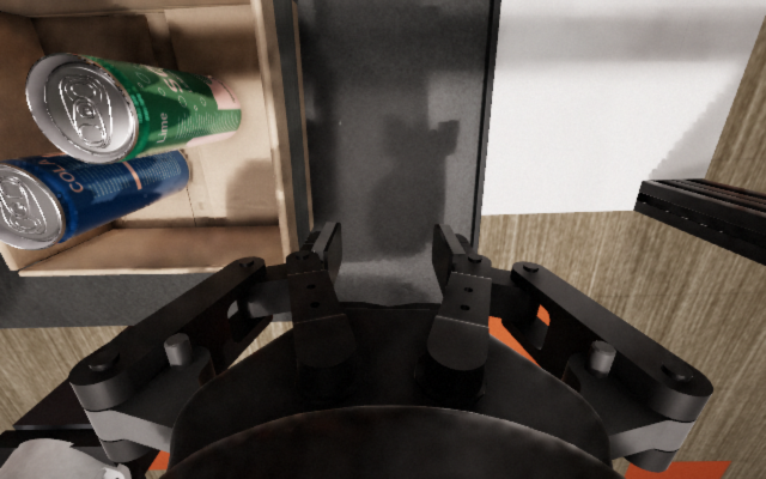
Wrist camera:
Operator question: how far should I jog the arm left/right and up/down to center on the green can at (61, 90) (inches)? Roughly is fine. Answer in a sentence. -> The horizontal and vertical correction to target the green can at (61, 90) is 6 in to the left and 3 in up.
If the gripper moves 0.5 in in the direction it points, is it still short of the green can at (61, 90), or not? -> yes
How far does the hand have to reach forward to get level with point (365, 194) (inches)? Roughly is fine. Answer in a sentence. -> Point (365, 194) lies ahead of the gripper tips, along the gripper axis, by 6 in.
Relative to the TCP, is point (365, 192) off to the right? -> no
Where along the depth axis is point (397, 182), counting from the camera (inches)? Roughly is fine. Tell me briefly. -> The photo places point (397, 182) at a depth of 12 in.
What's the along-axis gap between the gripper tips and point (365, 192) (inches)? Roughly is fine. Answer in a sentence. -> The along-axis distance from the fingertips to point (365, 192) works out to 6 in.
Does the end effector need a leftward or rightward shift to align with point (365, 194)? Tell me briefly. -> To reach point (365, 194), the hand has to go left.
